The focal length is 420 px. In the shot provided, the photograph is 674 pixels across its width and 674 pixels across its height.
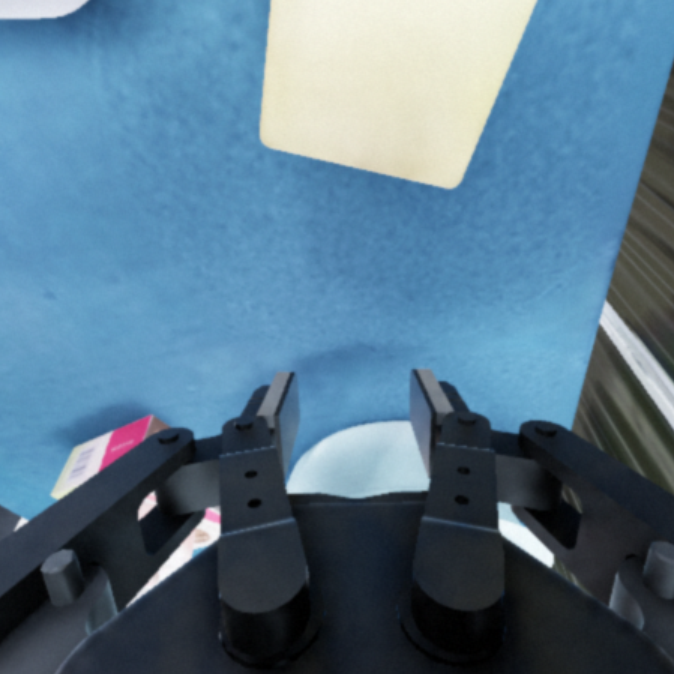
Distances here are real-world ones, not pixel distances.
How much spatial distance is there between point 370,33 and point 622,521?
13.4cm

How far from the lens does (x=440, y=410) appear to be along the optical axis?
0.12 metres

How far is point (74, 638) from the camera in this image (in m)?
0.06

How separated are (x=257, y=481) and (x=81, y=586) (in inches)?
1.32

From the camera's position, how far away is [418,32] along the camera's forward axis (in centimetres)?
11.9

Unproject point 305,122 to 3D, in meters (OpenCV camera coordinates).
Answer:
(-0.010, -0.067, 0.134)

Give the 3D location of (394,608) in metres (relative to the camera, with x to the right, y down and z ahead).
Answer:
(0.008, 0.040, 0.060)

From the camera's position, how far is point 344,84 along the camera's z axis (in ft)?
0.42

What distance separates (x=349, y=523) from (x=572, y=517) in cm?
6.2

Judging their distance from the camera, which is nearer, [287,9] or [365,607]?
[365,607]

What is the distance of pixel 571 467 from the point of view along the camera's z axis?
8.9 cm

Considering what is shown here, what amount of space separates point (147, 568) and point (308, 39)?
14.2cm

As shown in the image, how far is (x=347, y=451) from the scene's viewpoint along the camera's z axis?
0.33 meters

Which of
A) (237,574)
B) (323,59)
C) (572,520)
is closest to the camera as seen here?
(237,574)

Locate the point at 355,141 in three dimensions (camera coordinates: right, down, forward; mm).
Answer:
(6, -63, 138)

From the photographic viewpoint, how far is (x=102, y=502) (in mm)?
84

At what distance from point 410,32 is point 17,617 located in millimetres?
156

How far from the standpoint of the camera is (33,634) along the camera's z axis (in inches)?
2.57

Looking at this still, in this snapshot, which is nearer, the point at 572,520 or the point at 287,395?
the point at 572,520

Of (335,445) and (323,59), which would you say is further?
(335,445)

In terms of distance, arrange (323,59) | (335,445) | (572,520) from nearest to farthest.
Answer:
(572,520) → (323,59) → (335,445)

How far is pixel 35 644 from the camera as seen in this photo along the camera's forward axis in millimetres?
64

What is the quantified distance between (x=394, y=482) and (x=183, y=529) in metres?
0.21
